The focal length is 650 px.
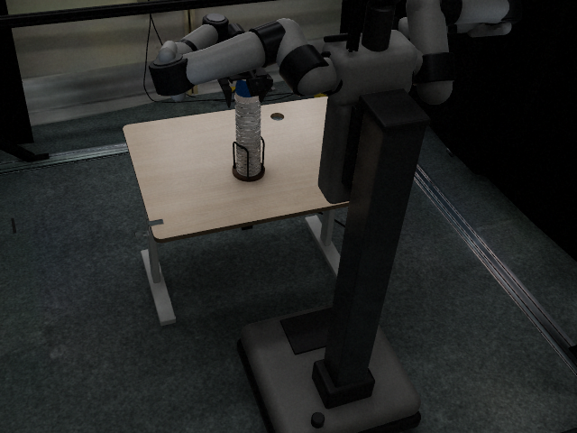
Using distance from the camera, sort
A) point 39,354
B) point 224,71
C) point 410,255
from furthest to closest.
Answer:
point 410,255
point 39,354
point 224,71

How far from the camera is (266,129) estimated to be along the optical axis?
233.2 cm

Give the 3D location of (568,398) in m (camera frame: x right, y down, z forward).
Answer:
(0.991, 0.643, 2.315)

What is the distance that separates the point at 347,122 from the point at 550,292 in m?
1.626

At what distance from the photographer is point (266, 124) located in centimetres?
235.7

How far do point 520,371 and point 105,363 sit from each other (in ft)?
4.914

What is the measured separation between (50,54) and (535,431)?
8.740 feet

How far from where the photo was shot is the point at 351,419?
1.987 meters

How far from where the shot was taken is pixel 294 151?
7.370 feet

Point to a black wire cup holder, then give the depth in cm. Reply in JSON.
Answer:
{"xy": [259, 175], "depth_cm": 211.6}

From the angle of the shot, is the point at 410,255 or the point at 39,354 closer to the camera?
the point at 39,354

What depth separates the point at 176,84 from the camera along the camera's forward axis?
4.456 feet

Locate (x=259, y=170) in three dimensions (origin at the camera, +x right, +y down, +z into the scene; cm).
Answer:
(-9.5, -15.1, 212.1)

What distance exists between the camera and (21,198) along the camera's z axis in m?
2.915

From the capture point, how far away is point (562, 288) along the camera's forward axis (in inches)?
106.63

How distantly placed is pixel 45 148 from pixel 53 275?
864 millimetres

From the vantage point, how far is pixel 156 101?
139.60 inches

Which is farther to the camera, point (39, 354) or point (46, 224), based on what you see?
point (46, 224)
